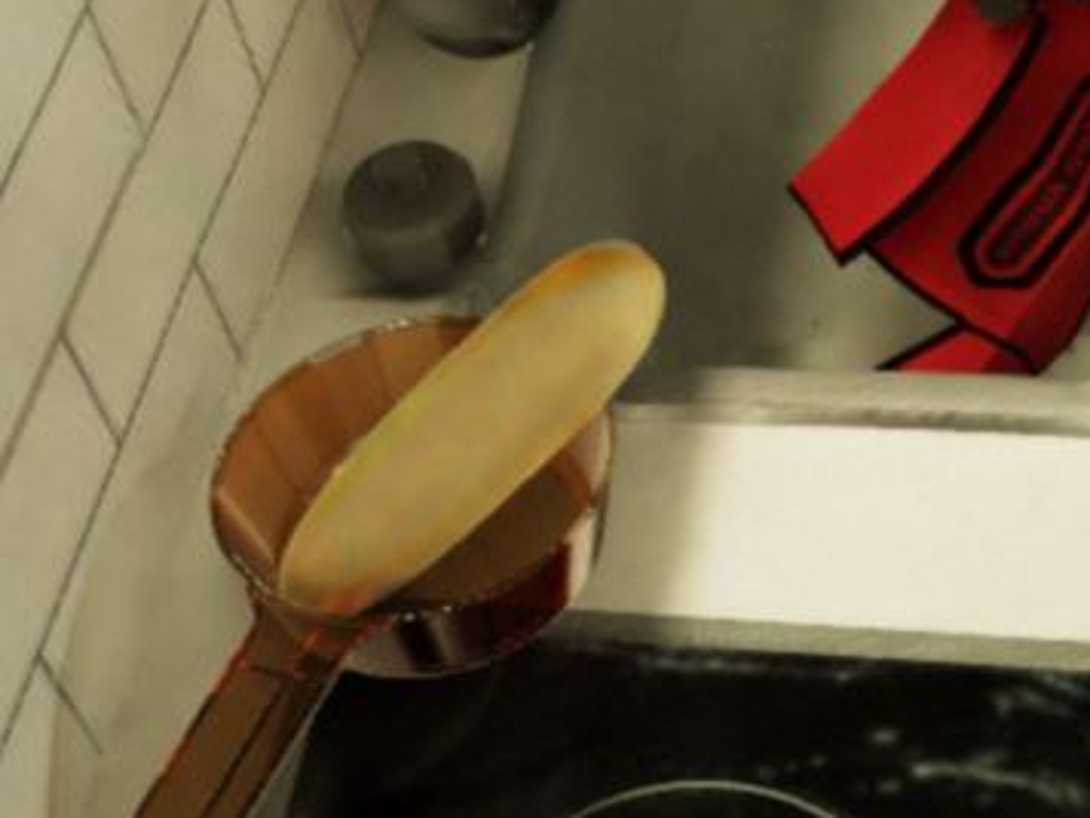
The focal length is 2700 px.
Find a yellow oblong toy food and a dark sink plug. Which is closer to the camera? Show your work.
Yellow oblong toy food: at (491, 442), depth ≈ 52.4 cm
Dark sink plug: at (408, 185), depth ≈ 60.6 cm
Depths: 52.4 < 60.6
Answer: yellow oblong toy food
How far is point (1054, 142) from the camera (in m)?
0.606
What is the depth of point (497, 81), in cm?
65.4
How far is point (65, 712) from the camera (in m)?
0.520
